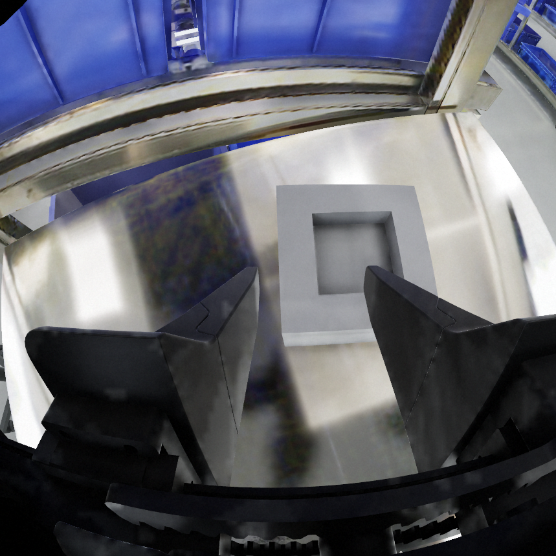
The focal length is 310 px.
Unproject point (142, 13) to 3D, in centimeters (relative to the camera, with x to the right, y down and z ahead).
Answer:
(-13.2, -24.7, 19.7)

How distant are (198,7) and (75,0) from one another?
5.36 inches

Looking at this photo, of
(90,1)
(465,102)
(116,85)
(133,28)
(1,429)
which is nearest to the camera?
(90,1)

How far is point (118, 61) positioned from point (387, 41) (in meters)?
0.34

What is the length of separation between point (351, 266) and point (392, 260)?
1.05 inches

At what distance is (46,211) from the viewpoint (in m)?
1.21

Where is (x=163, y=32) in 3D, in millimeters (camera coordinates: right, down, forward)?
(-118, -244, 228)

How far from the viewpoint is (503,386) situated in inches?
1.74

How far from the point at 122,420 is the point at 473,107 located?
60.4cm

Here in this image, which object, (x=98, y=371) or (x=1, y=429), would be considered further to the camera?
(x=1, y=429)

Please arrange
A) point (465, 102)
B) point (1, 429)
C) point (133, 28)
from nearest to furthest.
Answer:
point (133, 28), point (465, 102), point (1, 429)

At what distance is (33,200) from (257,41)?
0.32 m

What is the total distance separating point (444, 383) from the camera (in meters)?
0.06

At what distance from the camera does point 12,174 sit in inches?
9.83

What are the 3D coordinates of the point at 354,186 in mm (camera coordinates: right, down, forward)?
(47, -57, 184)

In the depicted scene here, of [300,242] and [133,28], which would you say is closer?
[300,242]

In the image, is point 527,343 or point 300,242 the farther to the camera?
point 300,242

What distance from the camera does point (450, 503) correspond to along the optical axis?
0.03m

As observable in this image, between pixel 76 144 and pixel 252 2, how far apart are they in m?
0.24

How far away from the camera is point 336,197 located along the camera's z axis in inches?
7.14

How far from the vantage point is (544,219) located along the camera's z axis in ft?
3.66

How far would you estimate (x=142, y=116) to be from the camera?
0.918 feet

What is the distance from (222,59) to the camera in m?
0.29
